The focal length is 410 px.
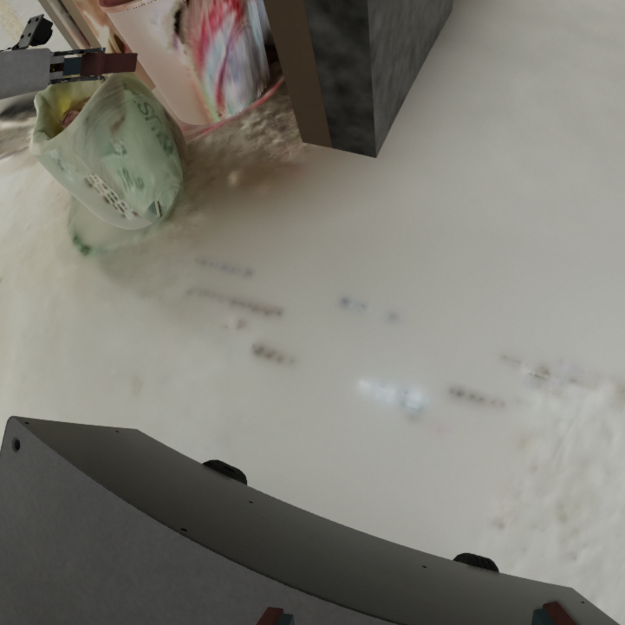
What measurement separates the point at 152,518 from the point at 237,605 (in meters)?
0.077

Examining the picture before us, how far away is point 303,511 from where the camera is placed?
15.23 inches

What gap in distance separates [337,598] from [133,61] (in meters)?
0.508

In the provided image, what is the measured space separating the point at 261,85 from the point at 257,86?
0.046ft

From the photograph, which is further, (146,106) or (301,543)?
(146,106)

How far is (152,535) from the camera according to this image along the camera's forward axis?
0.227m

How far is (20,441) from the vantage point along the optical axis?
0.881ft

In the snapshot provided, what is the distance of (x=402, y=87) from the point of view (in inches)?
28.27

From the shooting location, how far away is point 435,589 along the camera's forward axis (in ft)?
0.824

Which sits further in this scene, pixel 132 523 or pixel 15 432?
pixel 15 432

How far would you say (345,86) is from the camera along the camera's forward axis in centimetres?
58.2

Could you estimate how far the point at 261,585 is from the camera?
0.205 m

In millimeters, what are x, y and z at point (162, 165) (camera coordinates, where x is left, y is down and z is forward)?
(297, -282, 724)

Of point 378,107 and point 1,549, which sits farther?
point 378,107

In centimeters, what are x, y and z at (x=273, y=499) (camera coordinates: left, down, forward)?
(4.6, 19.1, 39.1)

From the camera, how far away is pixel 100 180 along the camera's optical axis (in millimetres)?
631
